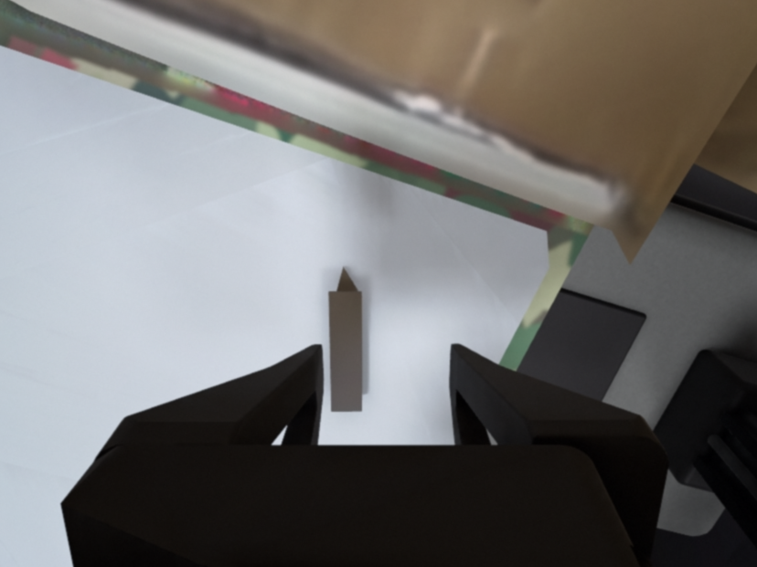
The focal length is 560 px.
From the wrist camera view, how far is the metal bar at pixel column 345, row 343 from the fingertips? Reply in plain English.
The metal bar at pixel column 345, row 343 is located 5.1 cm from the end effector's fingertips.
In this image, how far are the gripper's fingertips from the point at column 576, row 211? Reply in plain English.
Distance from the fingertips to the point at column 576, row 211: 9.1 cm.
Is the pointing axis of your fingers within 3 cm of the point at column 264, row 340? True or false?
False
Along the tool's pointing axis, how far past the tip is the point at column 264, row 340? Reply in plain English.
In the pointing direction, the distance still to close between the jaws and the point at column 264, row 340 is 5.4 cm.
